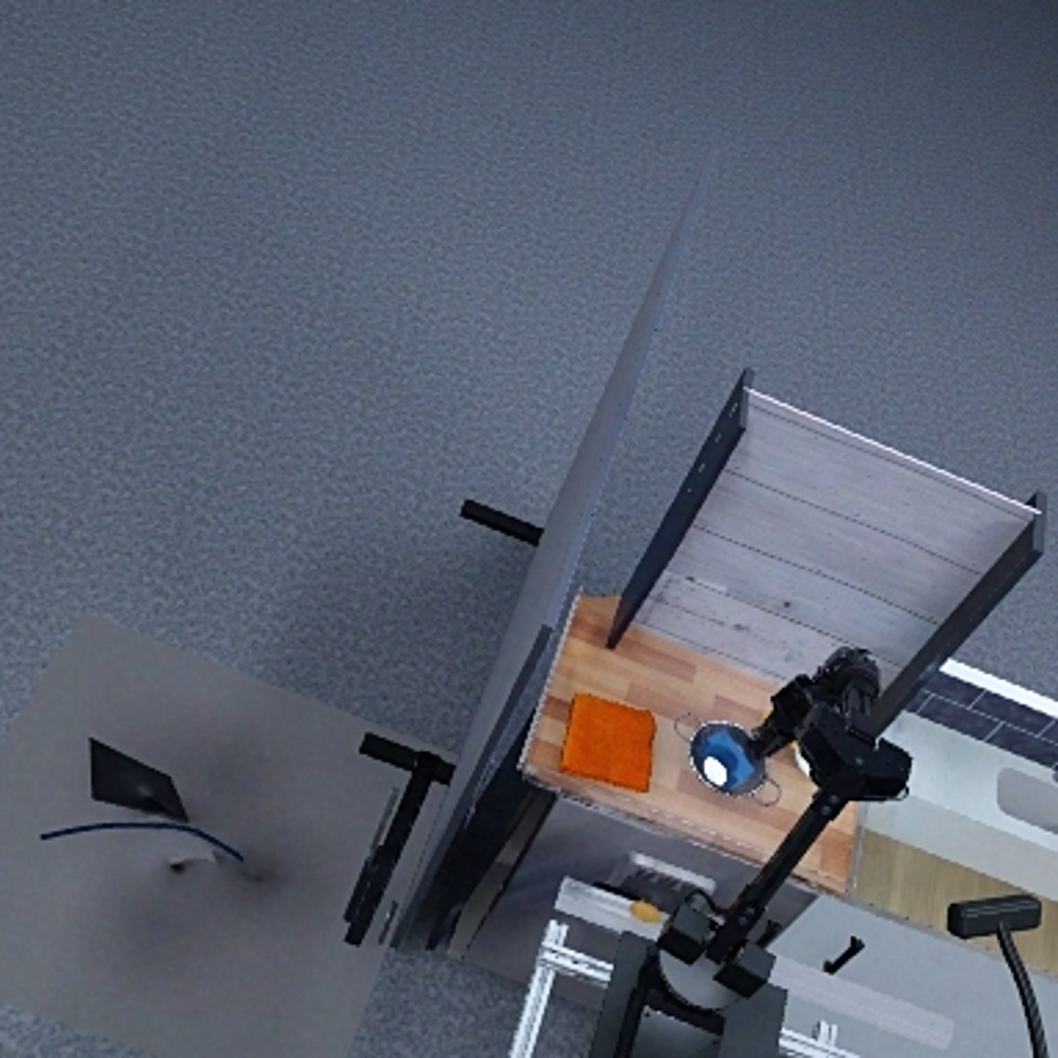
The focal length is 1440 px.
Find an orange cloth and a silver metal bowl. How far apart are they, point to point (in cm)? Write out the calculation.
Orange cloth: pixel (598, 749), depth ≈ 163.0 cm
Silver metal bowl: pixel (714, 774), depth ≈ 163.0 cm
Offset across the image ≈ 13.4 cm
Depth offset = 163.0 − 163.0 = 0.0 cm
Distance = √(offset across the image² + depth offset²) = √(13.4² + 0.0²) = 13.4 cm
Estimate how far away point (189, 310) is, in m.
2.618
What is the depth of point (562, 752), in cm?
162.2
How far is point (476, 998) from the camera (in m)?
2.065
